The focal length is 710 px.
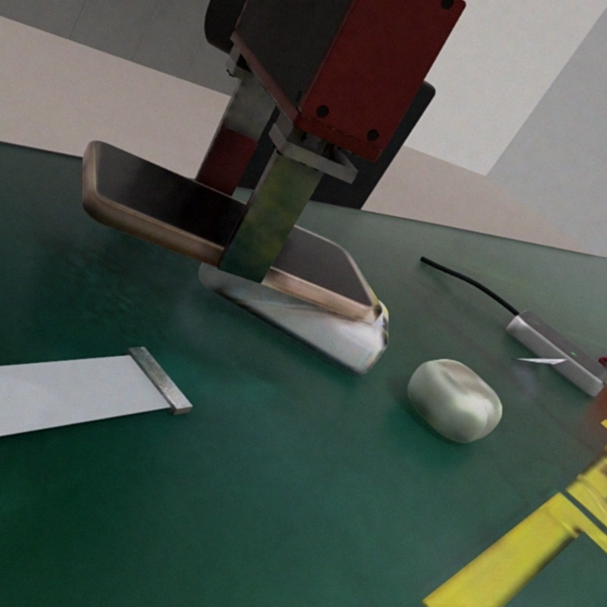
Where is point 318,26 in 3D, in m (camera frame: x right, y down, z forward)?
(0.007, -0.116, 0.299)

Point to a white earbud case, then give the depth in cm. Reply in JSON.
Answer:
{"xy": [442, 405], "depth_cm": 40.6}

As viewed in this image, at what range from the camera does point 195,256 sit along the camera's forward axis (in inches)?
14.03

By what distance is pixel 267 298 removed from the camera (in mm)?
403

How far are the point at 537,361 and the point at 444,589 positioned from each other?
0.346 meters

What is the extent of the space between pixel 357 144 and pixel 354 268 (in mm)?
151

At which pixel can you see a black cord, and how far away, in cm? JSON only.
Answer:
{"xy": [504, 305], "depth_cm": 71.5}

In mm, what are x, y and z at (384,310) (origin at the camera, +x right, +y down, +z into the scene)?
(51, 4, 448)

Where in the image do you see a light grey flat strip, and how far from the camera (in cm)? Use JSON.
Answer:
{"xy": [86, 380], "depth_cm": 27.9}

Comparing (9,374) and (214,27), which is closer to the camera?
(9,374)

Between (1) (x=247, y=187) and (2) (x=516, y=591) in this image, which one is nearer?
(2) (x=516, y=591)

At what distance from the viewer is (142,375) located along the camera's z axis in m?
0.302

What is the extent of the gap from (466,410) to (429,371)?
0.032 metres

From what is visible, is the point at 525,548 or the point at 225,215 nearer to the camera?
the point at 525,548

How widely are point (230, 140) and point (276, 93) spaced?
0.104 m

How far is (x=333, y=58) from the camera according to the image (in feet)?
0.924

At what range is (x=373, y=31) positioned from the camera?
280 millimetres

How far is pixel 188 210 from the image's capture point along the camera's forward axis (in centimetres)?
37.8

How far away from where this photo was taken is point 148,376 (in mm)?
303

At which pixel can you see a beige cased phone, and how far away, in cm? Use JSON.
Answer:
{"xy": [179, 206], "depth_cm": 37.6}

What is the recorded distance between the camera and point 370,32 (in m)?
0.280
